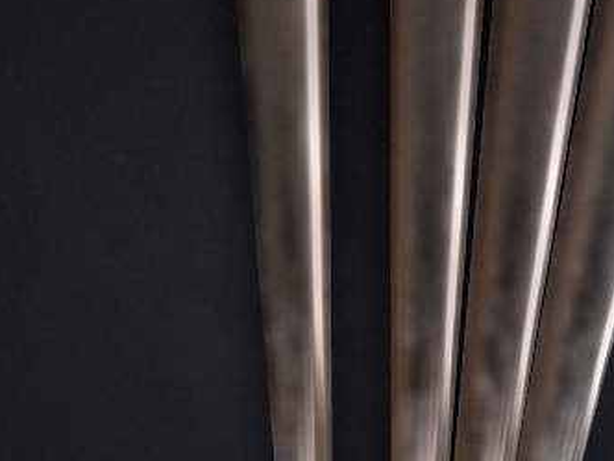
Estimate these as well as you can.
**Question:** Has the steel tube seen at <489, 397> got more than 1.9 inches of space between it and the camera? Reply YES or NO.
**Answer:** YES

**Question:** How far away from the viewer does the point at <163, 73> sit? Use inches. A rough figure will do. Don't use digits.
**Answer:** three inches

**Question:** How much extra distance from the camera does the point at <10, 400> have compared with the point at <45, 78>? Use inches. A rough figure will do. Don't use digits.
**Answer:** one inch

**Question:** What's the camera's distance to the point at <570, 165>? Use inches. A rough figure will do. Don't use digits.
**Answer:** three inches

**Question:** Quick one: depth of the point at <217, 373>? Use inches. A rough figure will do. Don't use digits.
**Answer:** four inches

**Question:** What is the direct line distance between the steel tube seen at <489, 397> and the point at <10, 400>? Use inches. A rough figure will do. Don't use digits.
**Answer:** four inches

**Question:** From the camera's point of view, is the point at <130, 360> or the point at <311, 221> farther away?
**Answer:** the point at <130, 360>

